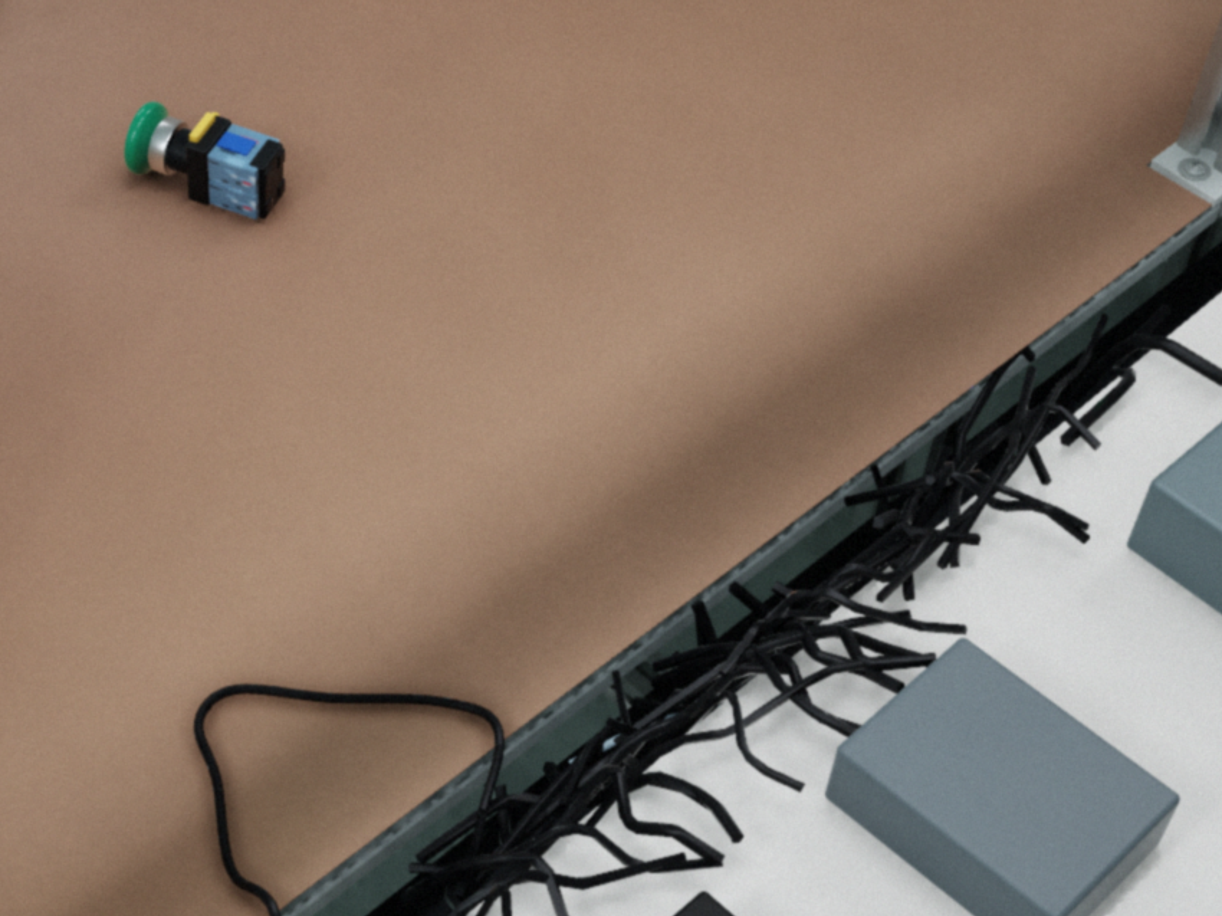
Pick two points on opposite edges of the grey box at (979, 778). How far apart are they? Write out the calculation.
True size ~ 12.5 cm
Opposite edges: (885, 703), (1116, 887)
Size in pixels = sqrt((1116 - 885)**2 + (887 - 703)**2) = 295 px
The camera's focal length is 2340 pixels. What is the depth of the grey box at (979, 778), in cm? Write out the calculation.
Distance = focal length * true size / size in pixels = 2340 * 12.5 / 295 = 99.2 cm
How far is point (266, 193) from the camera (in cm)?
123.2
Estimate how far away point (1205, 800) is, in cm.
105.0
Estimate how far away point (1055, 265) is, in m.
1.251
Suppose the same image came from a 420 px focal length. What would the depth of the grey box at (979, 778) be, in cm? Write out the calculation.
Distance = focal length * true size / size in pixels = 420 * 12.5 / 295 = 17.8 cm
